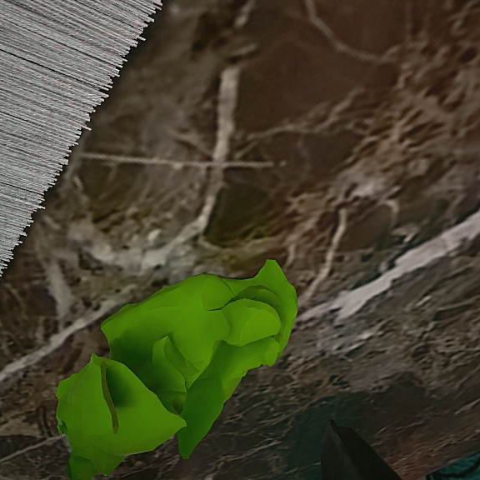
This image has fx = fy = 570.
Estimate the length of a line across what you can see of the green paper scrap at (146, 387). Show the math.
Real span ≈ 6.4 cm
Edge pixels: (68, 475), (245, 279)
Span in pixels = sqrt((245 - 68)^2 + (475 - 279)^2) = 264 px
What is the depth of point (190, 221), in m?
0.129
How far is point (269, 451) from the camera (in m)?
0.225
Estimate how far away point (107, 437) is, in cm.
12.4
